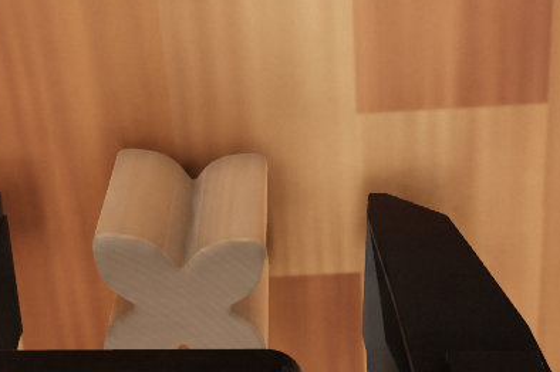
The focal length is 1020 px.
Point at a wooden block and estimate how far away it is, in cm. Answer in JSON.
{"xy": [182, 287], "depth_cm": 14.4}
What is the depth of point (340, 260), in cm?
17.3
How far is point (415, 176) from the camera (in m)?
0.17
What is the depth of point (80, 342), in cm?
18.0
